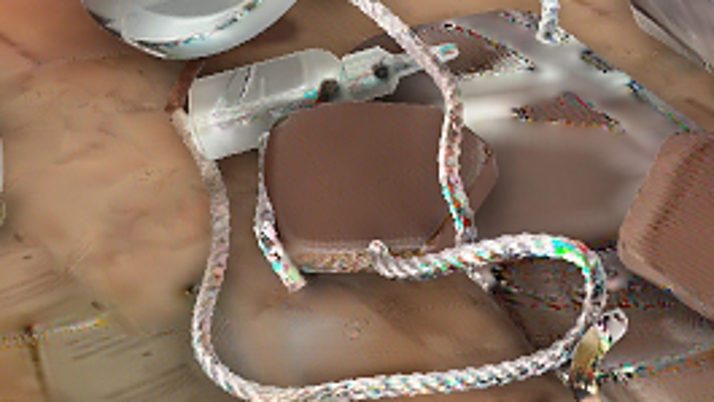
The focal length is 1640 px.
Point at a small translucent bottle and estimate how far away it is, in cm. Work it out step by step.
Position in the image: (249, 114)
Edges: (188, 124), (392, 66)
Size in the image = √((392 - 188)² + (124 - 66)²) = 212 px
Actual size ≈ 7.2 cm
Depth = focal length × actual size / size in the image = 1640 × 7.2 / 212 = 55.7 cm
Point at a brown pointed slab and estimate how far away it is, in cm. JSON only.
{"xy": [688, 230], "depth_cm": 51.8}
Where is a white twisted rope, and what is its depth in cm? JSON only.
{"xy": [208, 362], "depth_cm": 50.1}
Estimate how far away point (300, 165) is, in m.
0.541
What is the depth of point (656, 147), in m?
0.562
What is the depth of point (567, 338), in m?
0.490
